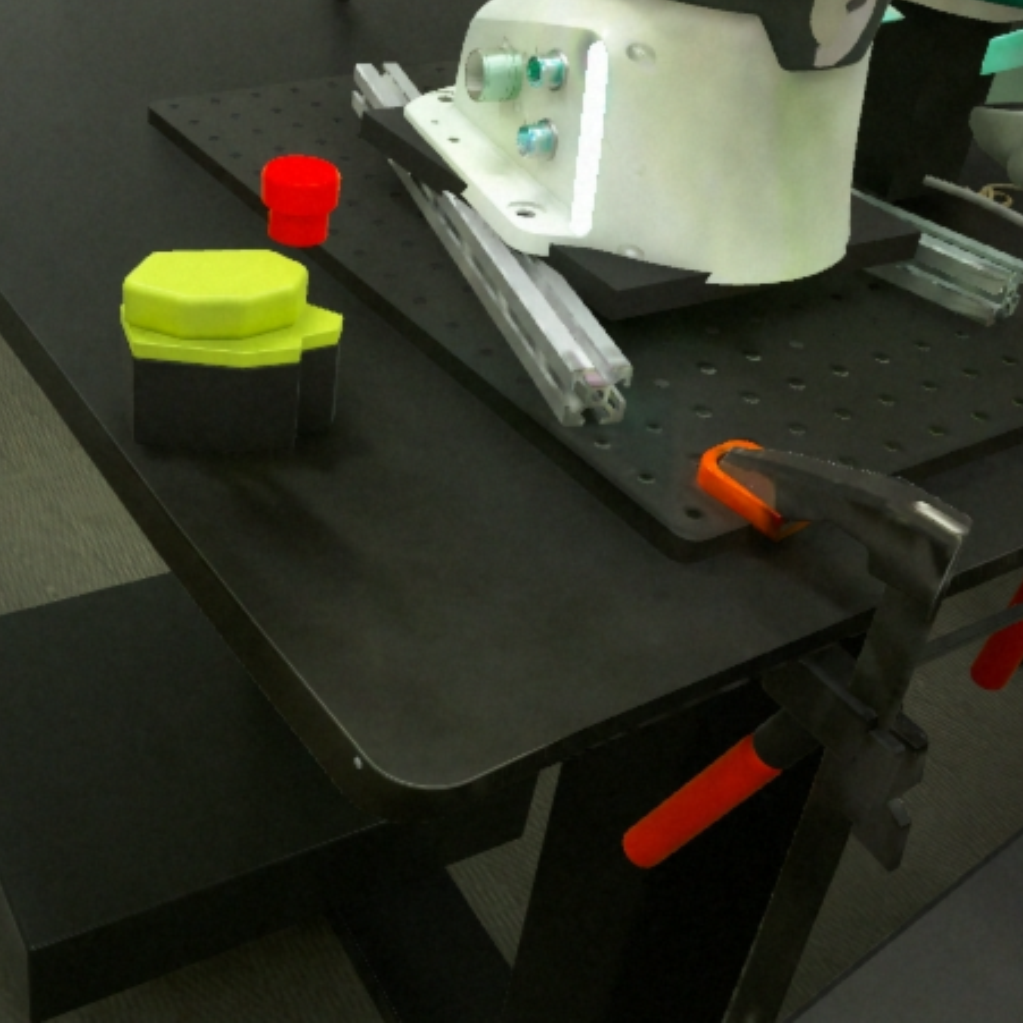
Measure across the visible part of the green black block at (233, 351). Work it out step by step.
Real size ~ 7.9 cm
Endpoints: (123, 351), (340, 351)
Size in the image = 340 - 123 = 217 px
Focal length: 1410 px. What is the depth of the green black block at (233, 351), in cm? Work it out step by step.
Depth = focal length * real size / size in the image = 1410 * 7.9 / 217 = 51.3 cm
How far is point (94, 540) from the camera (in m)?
1.692
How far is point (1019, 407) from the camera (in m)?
0.566
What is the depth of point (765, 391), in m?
0.563
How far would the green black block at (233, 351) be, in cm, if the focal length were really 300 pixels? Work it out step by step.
Depth = focal length * real size / size in the image = 300 * 7.9 / 217 = 10.9 cm
